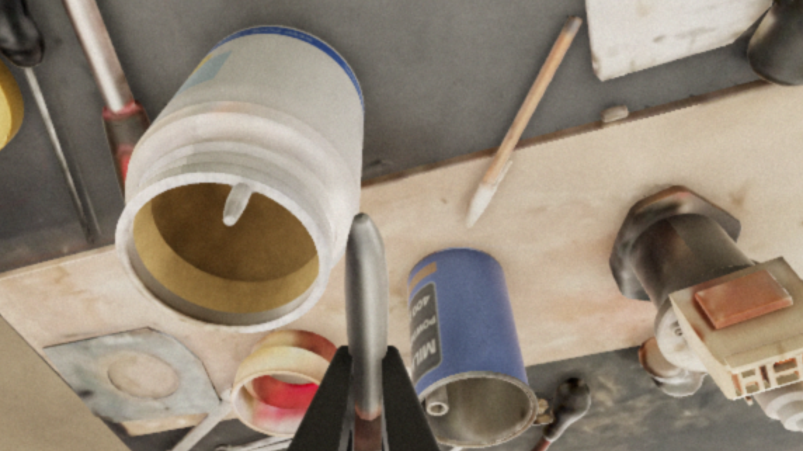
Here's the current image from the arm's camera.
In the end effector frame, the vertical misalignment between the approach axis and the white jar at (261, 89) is 1 cm up.
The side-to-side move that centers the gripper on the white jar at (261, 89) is 5 cm left.
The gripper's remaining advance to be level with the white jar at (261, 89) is 13 cm.
